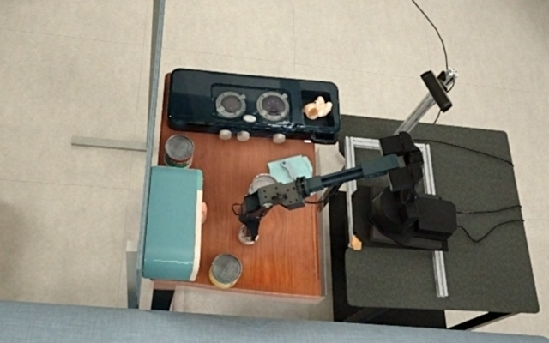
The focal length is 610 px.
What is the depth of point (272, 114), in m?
1.489
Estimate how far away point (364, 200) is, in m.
1.518
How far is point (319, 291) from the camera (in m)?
1.379
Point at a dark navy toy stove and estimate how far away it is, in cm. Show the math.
Location: (256, 111)
Endpoints: (168, 100), (340, 116)
Apparent span = sqrt((340 - 168)^2 + (116 - 100)^2) = 173 px
Actual span: about 42.7 cm
Distance from the camera = focal length * actual span / apparent span = 610 * 42.7 / 173 = 150.6 cm
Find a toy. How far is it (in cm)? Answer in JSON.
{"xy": [316, 111], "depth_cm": 150.7}
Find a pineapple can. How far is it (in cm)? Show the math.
Location: (220, 275)
Endpoints: (220, 286), (231, 253)
Apparent span = sqrt((231 - 220)^2 + (286 - 253)^2) = 35 px
Actual span: about 7.3 cm
Distance from the camera = focal length * actual span / apparent span = 610 * 7.3 / 35 = 127.2 cm
